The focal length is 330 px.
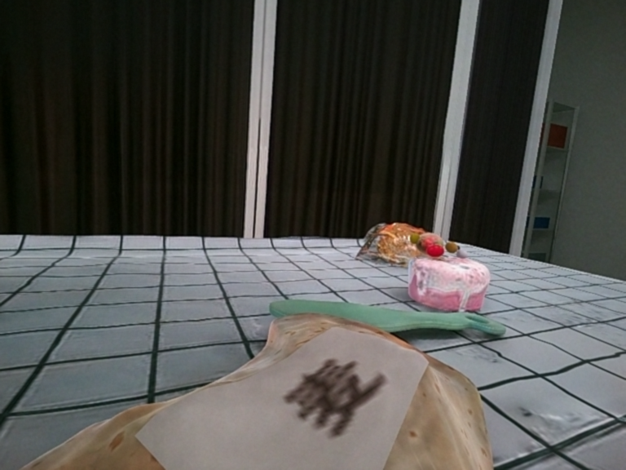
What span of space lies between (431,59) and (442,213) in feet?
1.35

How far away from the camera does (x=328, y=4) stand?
2.554 feet

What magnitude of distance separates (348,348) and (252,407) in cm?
3.3

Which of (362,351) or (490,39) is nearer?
(362,351)

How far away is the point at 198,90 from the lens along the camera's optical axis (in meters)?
0.70

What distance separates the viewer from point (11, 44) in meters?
0.55

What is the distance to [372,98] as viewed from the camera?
84.4 centimetres

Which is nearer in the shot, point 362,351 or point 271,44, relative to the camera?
point 362,351

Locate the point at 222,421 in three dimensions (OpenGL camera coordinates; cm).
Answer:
(-1.8, -3.7, -6.5)

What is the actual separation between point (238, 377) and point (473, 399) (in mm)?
78

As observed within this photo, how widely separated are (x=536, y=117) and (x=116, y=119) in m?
1.32

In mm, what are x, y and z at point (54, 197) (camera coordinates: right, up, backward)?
(-486, 71, -623)

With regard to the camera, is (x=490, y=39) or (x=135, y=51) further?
(x=490, y=39)

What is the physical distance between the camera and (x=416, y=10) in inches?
33.03

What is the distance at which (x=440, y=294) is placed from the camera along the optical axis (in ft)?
0.88

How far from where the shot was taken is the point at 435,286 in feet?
0.88

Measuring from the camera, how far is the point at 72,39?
59.2 centimetres
